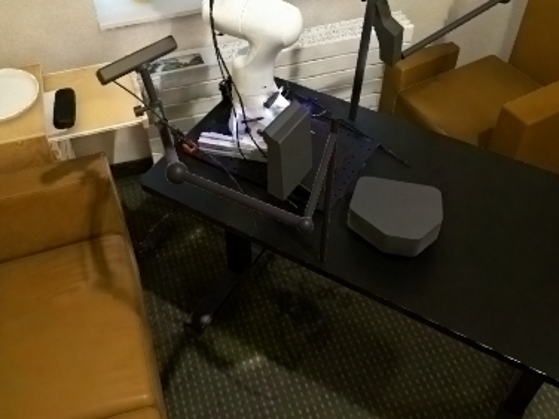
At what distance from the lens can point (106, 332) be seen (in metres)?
1.667

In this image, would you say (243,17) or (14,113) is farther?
(14,113)

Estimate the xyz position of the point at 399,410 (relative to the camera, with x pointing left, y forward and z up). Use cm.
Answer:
(-37.6, 202.5, -64.1)

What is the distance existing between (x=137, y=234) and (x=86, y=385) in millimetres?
1000

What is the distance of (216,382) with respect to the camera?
2.076 m

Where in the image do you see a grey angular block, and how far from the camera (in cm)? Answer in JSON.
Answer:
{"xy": [403, 223], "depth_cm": 145.3}

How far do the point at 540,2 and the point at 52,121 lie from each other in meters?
1.771

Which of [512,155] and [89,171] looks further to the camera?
[512,155]

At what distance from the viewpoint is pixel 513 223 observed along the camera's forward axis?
1.575 metres

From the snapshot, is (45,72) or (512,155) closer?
(512,155)

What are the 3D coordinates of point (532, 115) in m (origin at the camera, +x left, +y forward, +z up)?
(-0.760, 1.936, 0.285)

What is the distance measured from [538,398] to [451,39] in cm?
146.7

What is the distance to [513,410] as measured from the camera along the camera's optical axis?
1.929 m

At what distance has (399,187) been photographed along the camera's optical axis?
5.019 ft

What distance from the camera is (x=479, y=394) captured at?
2.069 m

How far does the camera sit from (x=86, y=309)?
5.610ft

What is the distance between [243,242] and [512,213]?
0.913 m

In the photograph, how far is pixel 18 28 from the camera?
6.705ft
